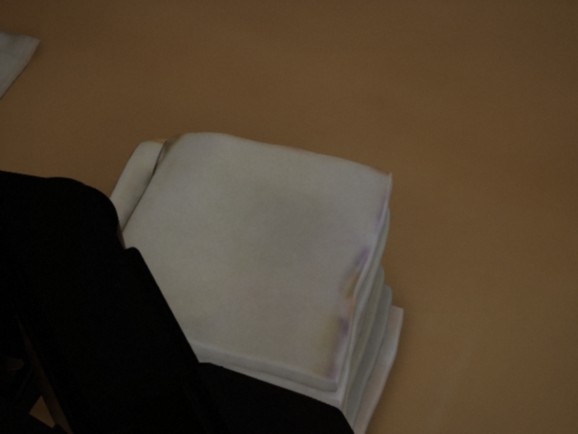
Need depth of the folded towel at (285, 212) from the camera.
1.36 meters
Estimate the true distance between the point at (577, 25) and the folded towel at (285, 212).
0.36 meters
Quick one: depth of the point at (354, 73)?
1.57 meters
